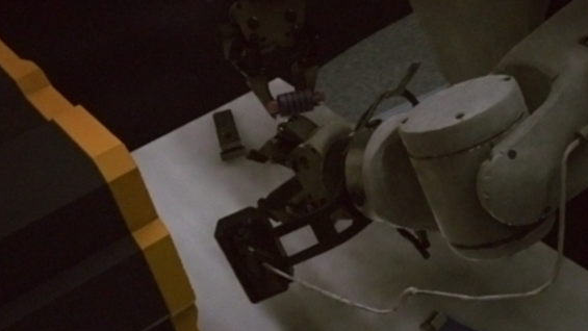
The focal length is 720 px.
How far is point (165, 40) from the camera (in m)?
1.91
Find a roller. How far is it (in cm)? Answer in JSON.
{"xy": [285, 103], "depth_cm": 68.9}
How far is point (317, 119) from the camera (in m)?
0.92
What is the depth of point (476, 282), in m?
0.67
